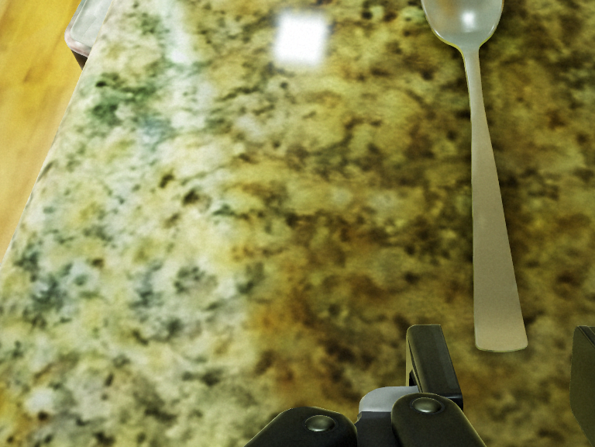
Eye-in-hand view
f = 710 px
<question>Which is closer to the end-of-arm tool, pixel (430, 272) or pixel (52, 274)?</question>
<answer>pixel (430, 272)</answer>
<question>How far is the metal spoon near (497, 334) beyond where the jaws currently end, along the gripper axis? (in mm) Digits only.</question>
<answer>54</answer>
<question>For pixel (46, 421), what's the left/right correction for the gripper? (in mm) Digits only. Positive means right.</question>
<answer>-130</answer>
